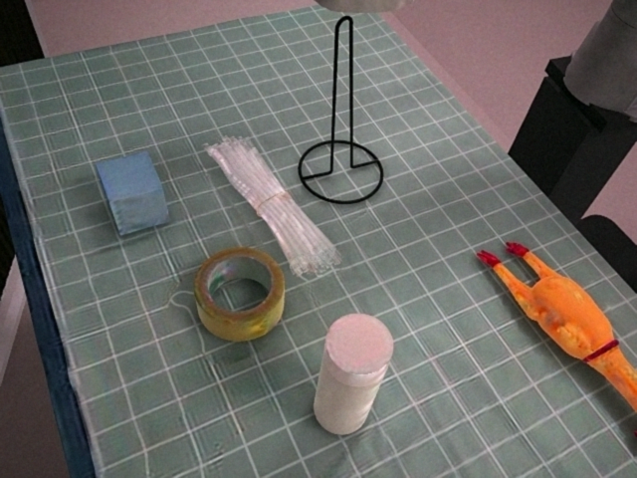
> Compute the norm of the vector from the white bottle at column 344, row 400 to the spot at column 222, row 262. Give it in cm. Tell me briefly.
About 23.8 cm.
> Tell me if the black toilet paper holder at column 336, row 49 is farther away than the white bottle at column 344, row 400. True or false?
true
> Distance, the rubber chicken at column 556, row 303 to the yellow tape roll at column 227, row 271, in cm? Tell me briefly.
Straight line: 39.8 cm.
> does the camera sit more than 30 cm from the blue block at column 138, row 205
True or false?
true
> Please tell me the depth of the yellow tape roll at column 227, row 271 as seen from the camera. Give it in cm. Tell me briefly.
I'd say 70.7 cm.
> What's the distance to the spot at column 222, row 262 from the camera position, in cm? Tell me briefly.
It's roughly 68.5 cm from the lens.
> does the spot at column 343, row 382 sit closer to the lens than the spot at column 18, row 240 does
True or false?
true
